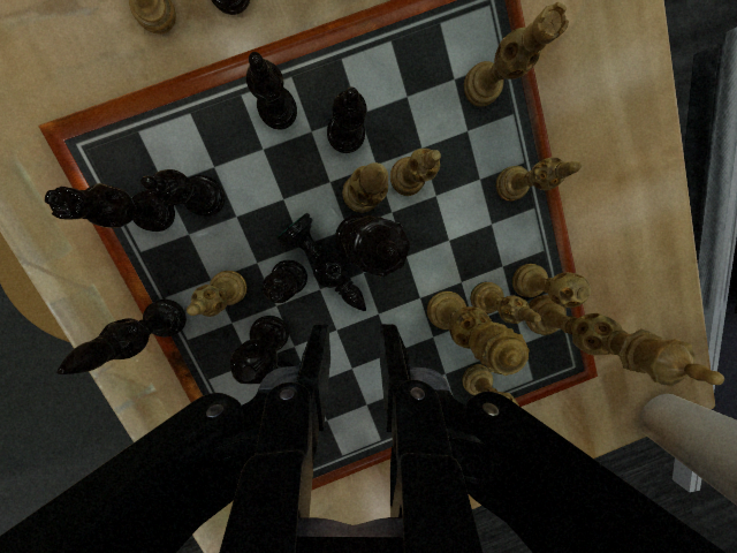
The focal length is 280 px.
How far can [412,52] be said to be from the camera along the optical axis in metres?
0.215

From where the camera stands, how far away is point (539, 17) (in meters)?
0.154

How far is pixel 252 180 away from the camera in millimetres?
214

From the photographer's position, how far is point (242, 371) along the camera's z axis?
169 mm

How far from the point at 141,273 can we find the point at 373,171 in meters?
0.204

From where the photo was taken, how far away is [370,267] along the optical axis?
134 millimetres

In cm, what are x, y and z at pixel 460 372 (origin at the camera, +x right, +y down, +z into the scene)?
(8.4, 9.1, 27.0)

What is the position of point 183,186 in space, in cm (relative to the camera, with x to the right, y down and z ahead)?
(-11.4, -5.5, 16.5)

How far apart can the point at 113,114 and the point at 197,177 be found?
71mm

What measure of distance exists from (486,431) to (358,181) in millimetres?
141

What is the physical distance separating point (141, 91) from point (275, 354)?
0.212 metres

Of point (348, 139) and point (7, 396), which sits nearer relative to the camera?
point (348, 139)

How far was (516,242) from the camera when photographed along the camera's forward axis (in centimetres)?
25.5

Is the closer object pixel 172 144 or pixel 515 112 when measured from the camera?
pixel 172 144

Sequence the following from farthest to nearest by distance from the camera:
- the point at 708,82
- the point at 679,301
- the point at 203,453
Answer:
the point at 708,82, the point at 679,301, the point at 203,453

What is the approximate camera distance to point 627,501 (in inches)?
2.16

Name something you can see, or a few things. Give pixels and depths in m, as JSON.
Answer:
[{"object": "light wooden chess pawn", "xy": [212, 297], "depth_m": 0.178}]

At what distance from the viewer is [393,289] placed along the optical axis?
0.247m
